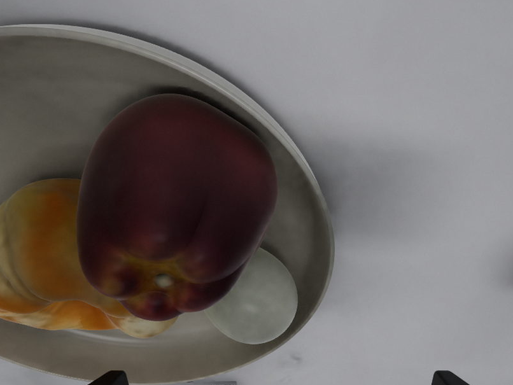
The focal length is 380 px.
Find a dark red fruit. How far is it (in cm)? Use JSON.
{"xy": [137, 214], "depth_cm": 10.0}
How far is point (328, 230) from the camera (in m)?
0.171
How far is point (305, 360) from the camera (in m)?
0.300
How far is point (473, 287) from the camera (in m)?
0.258
